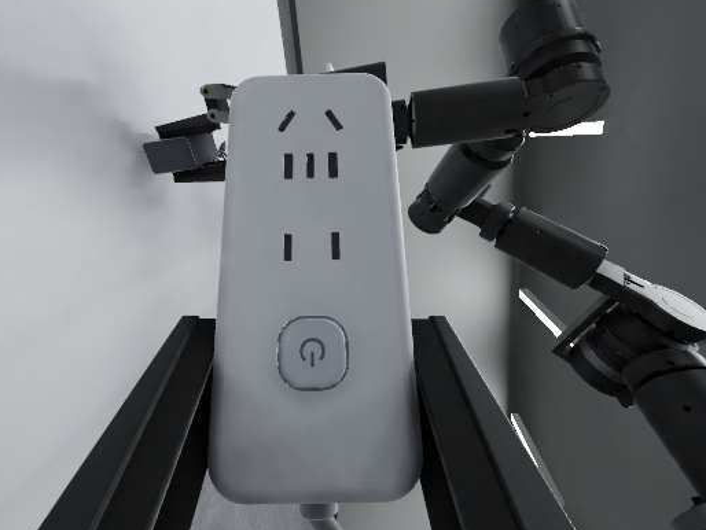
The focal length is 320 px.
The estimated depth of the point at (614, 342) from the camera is 47.1 cm.
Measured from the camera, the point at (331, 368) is 7.8 cm away.
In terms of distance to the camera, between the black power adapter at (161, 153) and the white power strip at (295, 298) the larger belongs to the black power adapter.
